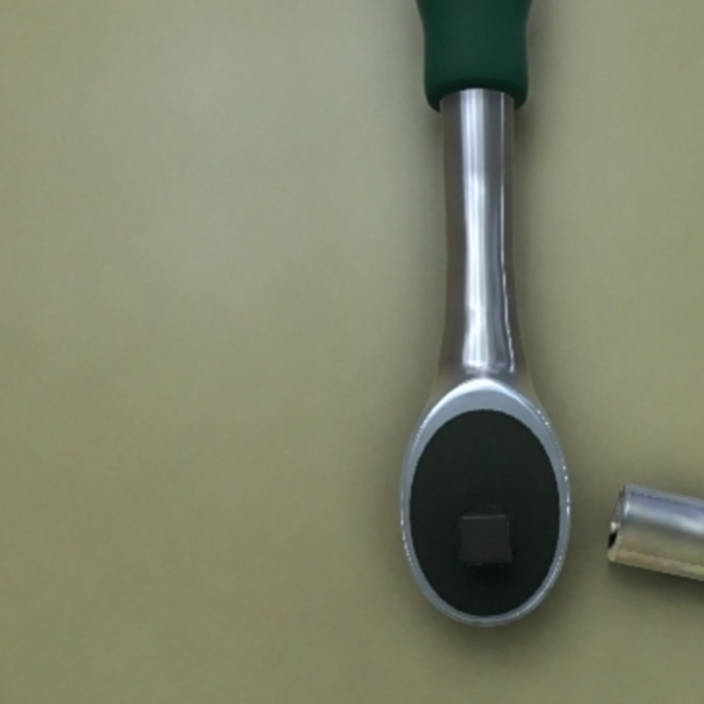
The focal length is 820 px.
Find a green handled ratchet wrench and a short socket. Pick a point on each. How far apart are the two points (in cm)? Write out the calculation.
Green handled ratchet wrench: at (490, 479), depth ≈ 11.2 cm
Short socket: at (639, 510), depth ≈ 11.4 cm
Gap across the image ≈ 2.1 cm
Depth gap = 11.4 − 11.2 = 0.2 cm
Straight-line distance = √(gap across the image² + depth gap²) = √(2.1² + 0.2²) = 2.1 cm
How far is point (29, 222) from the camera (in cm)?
13.5
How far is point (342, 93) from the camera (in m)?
0.14
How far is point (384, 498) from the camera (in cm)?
12.7
